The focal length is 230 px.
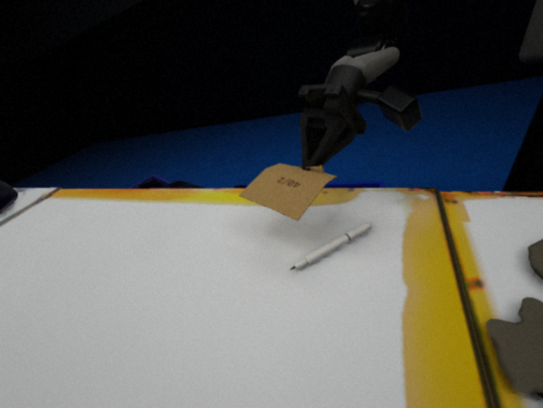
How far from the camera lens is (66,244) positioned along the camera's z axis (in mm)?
511

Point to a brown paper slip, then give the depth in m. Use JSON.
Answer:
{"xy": [291, 193], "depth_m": 0.297}

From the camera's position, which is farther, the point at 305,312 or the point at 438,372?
the point at 305,312

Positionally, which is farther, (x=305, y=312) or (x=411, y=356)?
(x=305, y=312)

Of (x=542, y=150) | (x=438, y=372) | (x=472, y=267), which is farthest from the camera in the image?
(x=542, y=150)

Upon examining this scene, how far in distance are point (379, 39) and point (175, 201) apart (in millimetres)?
485

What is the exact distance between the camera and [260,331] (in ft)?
0.83

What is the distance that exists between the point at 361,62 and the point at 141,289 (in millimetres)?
448

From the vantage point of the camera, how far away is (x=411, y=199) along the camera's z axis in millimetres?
349

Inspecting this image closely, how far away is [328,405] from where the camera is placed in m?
0.19

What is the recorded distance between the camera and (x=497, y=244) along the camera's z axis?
261 mm

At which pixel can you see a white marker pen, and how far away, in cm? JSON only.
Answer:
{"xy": [313, 255], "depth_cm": 30.1}

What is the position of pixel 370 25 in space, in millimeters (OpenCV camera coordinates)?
(142, -255, 330)

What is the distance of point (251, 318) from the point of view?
267 millimetres

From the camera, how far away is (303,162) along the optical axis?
33.1cm

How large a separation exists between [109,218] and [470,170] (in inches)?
77.84

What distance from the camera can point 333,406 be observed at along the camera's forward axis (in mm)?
190

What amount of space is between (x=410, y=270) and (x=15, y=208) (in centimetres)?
116.7

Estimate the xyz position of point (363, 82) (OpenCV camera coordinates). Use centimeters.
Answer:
(12.4, -16.4, 31.1)
